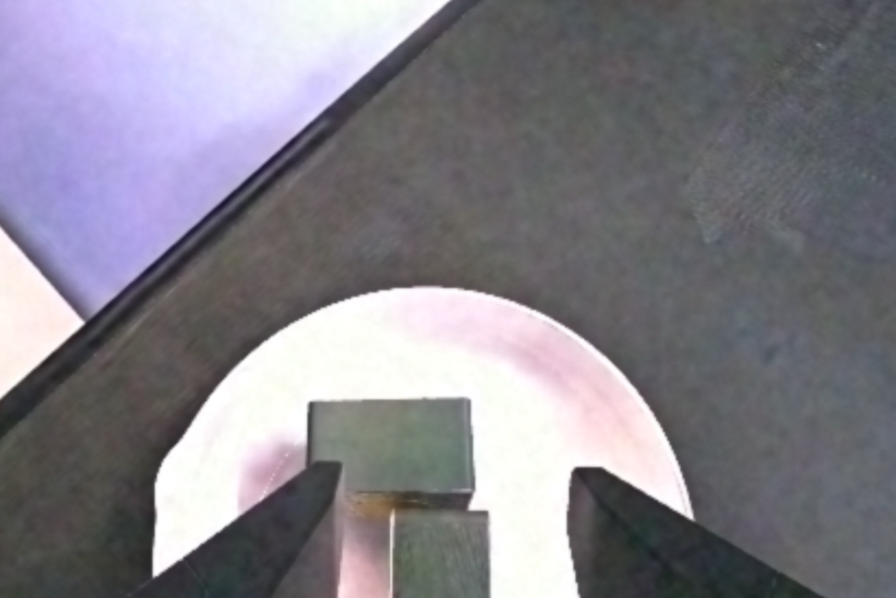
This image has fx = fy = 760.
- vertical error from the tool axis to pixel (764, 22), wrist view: up 8cm
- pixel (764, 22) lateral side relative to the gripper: right
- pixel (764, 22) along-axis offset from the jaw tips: 19cm
